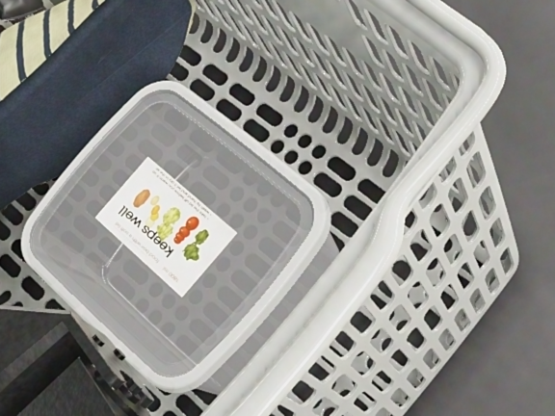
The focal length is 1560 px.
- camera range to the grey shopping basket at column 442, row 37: 29.8 in.
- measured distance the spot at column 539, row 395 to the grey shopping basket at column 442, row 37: 10.7 in.
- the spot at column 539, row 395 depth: 36.6 in.
